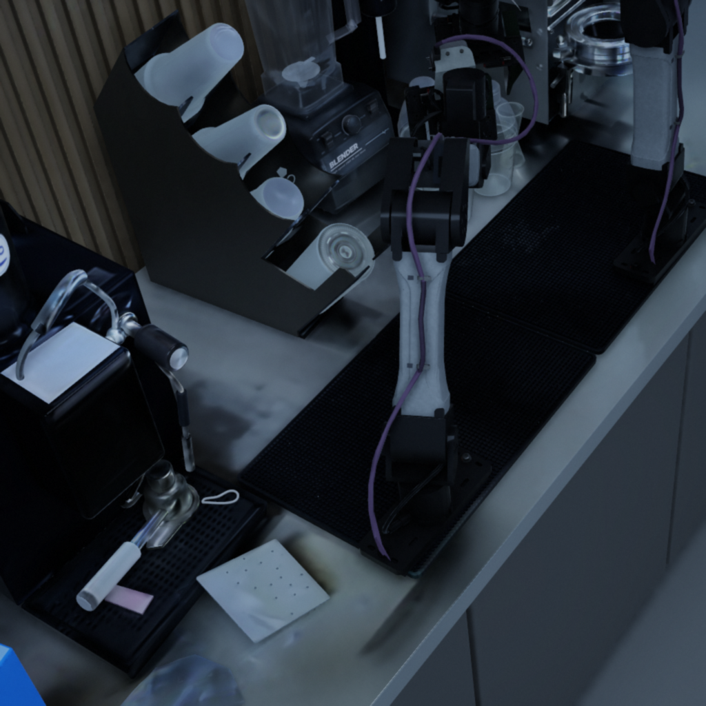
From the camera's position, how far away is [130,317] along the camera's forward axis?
1367 mm

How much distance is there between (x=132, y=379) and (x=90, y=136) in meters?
0.64

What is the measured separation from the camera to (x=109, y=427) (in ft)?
4.20

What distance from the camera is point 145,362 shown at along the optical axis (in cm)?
143.2

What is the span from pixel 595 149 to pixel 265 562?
0.97m

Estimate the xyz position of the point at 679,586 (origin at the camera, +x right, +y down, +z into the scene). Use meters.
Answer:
(0.640, 0.458, 2.287)

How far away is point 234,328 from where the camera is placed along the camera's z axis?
1.79 meters

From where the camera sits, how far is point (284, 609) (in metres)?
1.38

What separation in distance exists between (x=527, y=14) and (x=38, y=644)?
124.1cm

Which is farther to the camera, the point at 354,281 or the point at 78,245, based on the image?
the point at 354,281

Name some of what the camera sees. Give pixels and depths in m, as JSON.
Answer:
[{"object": "white perforated board", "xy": [281, 591], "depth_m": 1.404}, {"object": "portafilter", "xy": [167, 487], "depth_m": 1.466}]

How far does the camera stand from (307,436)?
1.59 m

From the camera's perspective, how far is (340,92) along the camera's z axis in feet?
6.30

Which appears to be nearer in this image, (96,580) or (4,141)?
(96,580)

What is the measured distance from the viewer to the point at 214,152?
63.49 inches

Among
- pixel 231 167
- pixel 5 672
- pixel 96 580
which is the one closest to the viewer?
pixel 5 672

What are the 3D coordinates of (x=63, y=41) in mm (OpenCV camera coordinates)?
(-415, -448, 1673)

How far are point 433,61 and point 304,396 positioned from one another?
505 millimetres
